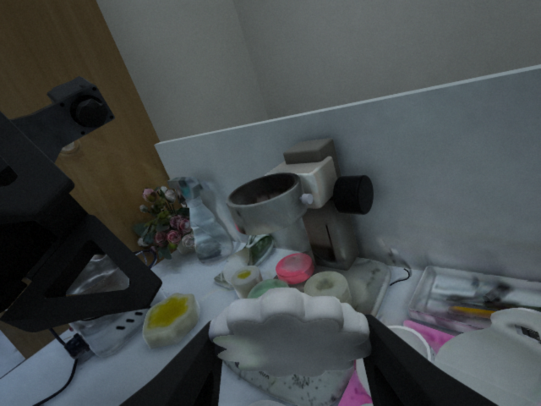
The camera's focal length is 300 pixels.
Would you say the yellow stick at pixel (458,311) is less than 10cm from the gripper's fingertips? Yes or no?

no

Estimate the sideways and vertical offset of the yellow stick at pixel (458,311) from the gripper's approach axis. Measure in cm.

right 20.9cm, down 17.0cm

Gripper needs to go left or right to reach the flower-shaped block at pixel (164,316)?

left

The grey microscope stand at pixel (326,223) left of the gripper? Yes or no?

no

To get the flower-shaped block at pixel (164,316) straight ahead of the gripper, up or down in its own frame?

down

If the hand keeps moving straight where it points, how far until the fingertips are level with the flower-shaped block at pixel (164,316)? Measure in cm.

29.6cm

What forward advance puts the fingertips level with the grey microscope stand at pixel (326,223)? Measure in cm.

30.8cm

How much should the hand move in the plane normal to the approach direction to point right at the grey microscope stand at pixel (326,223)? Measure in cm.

right 6.9cm, down 10.9cm

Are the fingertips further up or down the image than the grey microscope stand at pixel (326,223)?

down

